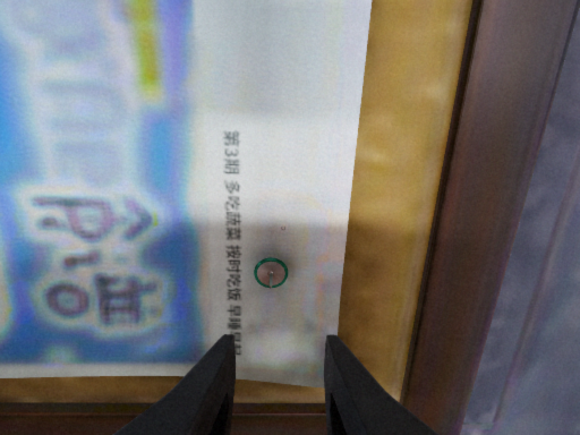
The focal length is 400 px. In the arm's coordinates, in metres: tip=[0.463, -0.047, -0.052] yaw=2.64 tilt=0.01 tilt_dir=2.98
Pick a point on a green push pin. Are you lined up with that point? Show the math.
Green push pin: at (271, 267)
Spot straight below the gripper: (280, 296)
Gap right in the picture ≈ -0.003 m
Gap up in the picture ≈ 0.012 m
Picture right, in the arm's axes = (cos(yaw), sin(yaw)) = (cos(2.64), sin(2.64)) = (-0.877, 0.481)
Picture up, in the arm's axes = (-sin(yaw), cos(yaw)) = (-0.481, -0.877)
Move = gap right * picture right + gap up * picture up = -0.003 * (-0.877, 0.481) + 0.012 * (-0.481, -0.877) = (-0.003, -0.012) m
Target = tip + move = (0.463, -0.047) + (-0.003, -0.012) = (0.460, -0.059) m
Length of the move = sqrt((-0.003)^2 + (-0.012)^2) = 0.012 m
Lined up (within 0.02 m)? 0.012 < 0.02, so yes
